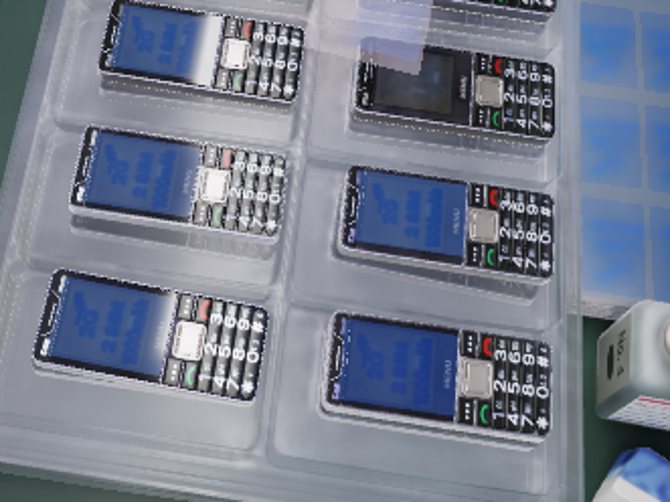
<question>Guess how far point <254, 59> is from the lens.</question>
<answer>24.8 in</answer>
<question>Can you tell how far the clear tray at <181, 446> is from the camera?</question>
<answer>21.8 in</answer>
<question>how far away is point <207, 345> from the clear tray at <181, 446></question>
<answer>2.1 in</answer>
